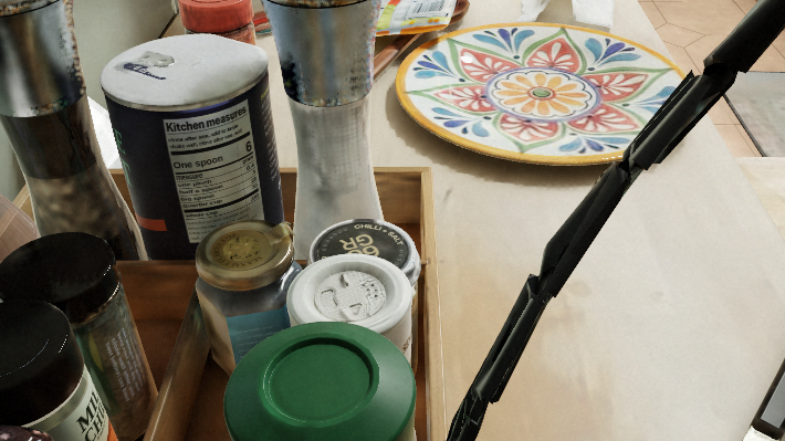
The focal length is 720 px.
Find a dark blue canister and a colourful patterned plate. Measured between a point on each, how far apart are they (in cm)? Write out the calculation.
Dark blue canister: at (158, 113), depth ~ 35.2 cm
Colourful patterned plate: at (581, 117), depth ~ 62.3 cm
Difference across the image ~ 27.7 cm
Depth difference = 62.3 - 35.2 = 27.1 cm
Straight-line distance = sqrt(difference across the image**2 + depth difference**2) = sqrt(27.7**2 + 27.1**2) = 38.8 cm
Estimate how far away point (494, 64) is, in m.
0.704
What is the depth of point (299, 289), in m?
0.290
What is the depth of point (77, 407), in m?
0.285
